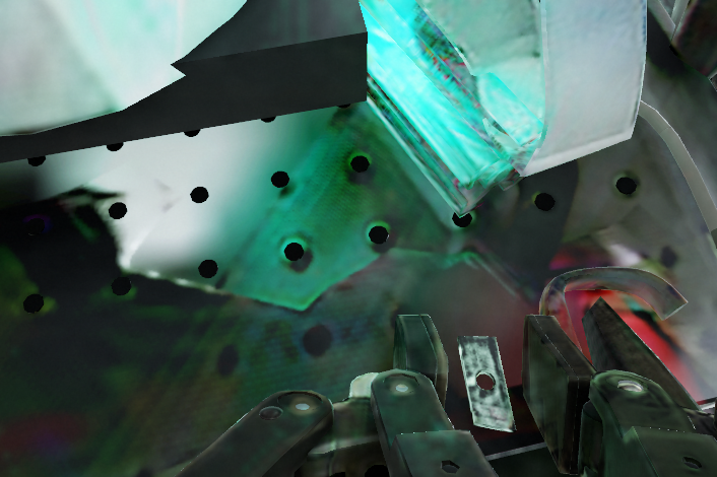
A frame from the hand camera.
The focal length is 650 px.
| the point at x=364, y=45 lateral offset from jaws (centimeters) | left: 2.8 |
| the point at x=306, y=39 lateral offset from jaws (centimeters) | left: 4.2 |
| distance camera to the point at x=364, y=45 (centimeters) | 16.7 |
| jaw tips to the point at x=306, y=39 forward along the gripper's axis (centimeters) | 1.3 |
